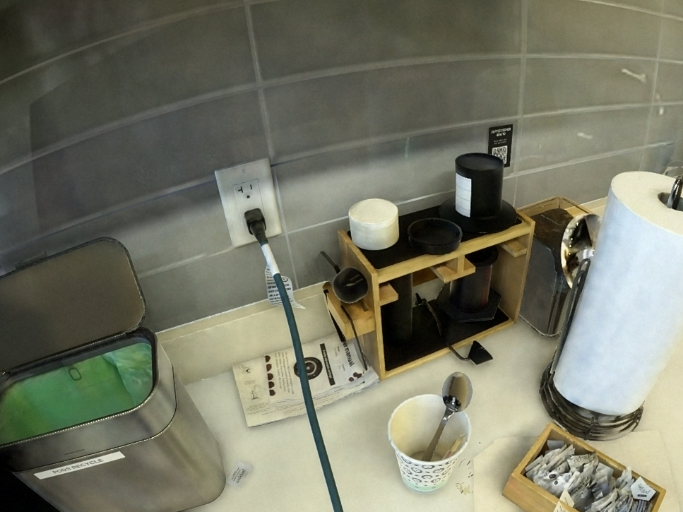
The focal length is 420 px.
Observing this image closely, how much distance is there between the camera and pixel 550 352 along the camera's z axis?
603 mm

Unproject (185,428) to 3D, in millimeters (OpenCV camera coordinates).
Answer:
(-169, 182, 408)

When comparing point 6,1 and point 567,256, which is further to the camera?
point 567,256

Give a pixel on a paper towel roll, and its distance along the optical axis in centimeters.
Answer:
(624,316), 36.7 centimeters

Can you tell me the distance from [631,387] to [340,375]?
1.319ft

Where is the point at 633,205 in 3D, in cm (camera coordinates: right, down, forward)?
(27.4, -5.1, 33.4)

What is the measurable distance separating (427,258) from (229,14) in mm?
377

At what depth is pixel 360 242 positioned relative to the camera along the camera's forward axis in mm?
543

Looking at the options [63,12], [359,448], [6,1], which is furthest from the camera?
[359,448]

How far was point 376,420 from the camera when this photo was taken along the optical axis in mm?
550

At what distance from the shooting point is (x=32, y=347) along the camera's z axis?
396mm

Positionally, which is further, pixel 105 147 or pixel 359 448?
pixel 359 448

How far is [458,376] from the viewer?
1.361ft

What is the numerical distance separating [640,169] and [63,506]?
1.228m

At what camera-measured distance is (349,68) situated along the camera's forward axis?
49.9 cm

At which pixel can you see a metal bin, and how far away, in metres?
[90,389], 0.441 metres

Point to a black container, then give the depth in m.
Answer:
(479,188), 0.533 m

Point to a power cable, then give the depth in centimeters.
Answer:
(270, 258), 47.9 centimeters

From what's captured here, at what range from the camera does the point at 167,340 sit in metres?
0.583

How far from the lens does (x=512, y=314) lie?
0.659m

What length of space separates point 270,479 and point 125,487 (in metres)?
0.187
